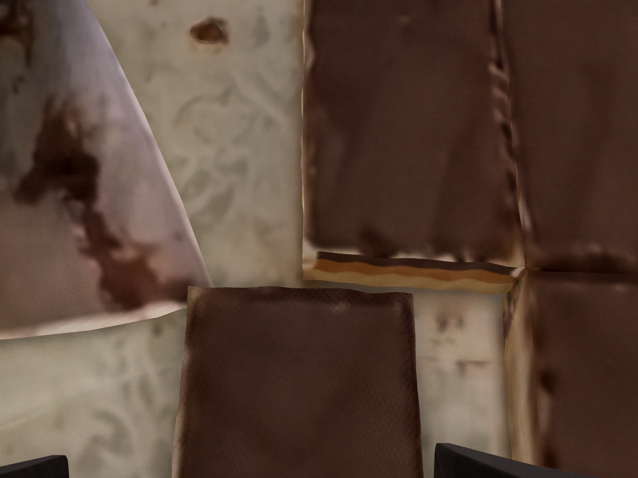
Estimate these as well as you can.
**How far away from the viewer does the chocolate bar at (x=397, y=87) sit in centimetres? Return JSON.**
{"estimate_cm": 18.5}

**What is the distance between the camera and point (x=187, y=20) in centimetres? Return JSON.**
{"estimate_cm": 22.1}

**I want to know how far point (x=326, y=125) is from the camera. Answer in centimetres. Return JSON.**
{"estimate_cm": 18.1}

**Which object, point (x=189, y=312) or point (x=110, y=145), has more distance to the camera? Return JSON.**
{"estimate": "point (x=110, y=145)"}

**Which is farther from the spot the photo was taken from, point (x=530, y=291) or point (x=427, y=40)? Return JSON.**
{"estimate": "point (x=427, y=40)"}

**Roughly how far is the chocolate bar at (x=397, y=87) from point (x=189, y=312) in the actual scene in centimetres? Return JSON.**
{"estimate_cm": 8.2}

